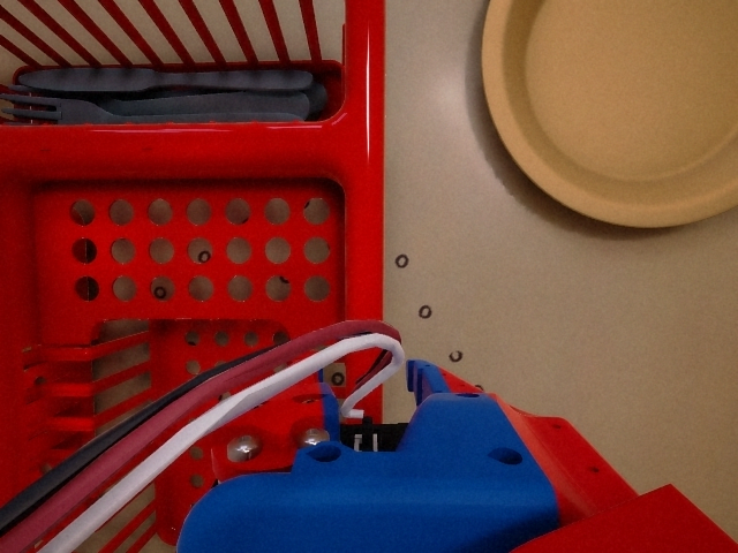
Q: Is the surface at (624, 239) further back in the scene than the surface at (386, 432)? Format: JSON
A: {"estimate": true}
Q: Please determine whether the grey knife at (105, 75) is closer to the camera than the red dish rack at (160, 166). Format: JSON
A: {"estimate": false}
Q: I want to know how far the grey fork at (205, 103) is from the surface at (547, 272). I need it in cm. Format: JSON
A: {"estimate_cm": 19.4}
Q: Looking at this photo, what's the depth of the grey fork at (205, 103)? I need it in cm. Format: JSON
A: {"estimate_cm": 19.2}
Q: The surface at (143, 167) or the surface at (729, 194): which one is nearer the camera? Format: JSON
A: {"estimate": "surface at (143, 167)"}
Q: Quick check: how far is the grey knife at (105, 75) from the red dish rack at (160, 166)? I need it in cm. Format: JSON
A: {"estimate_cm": 9.4}
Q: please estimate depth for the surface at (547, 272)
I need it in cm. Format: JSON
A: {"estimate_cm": 20.8}
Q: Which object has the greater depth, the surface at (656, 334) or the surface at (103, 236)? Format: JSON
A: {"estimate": "surface at (656, 334)"}
